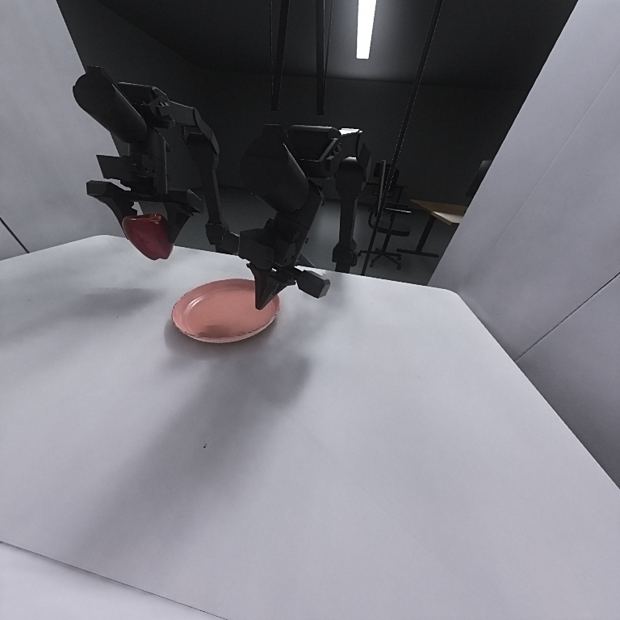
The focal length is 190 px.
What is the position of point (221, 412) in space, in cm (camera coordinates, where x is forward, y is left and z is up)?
(24.6, 11.4, -13.2)

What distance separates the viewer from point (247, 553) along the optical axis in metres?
0.160

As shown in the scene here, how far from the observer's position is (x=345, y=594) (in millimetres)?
149

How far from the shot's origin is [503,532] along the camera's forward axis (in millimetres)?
183

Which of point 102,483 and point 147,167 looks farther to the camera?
point 147,167

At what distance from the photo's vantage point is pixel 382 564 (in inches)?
6.35

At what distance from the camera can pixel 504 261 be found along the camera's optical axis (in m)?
0.444

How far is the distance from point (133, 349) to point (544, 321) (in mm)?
723

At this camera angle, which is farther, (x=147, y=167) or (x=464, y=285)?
(x=464, y=285)

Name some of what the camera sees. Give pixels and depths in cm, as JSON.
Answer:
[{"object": "pink plate", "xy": [232, 312], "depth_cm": 39.7}, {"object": "red apple", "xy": [149, 230], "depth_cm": 36.5}]

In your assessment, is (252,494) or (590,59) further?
(590,59)

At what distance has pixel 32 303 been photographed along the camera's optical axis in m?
0.373

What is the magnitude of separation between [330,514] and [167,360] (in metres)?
0.293

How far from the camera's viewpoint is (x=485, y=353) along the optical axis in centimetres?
37.3

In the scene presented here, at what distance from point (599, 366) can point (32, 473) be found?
0.705 meters

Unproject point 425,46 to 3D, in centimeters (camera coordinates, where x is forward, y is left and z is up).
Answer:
(75.7, -46.0, 104.7)

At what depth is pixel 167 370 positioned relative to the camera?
28.4 cm

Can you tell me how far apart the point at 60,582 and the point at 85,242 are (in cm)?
84.3
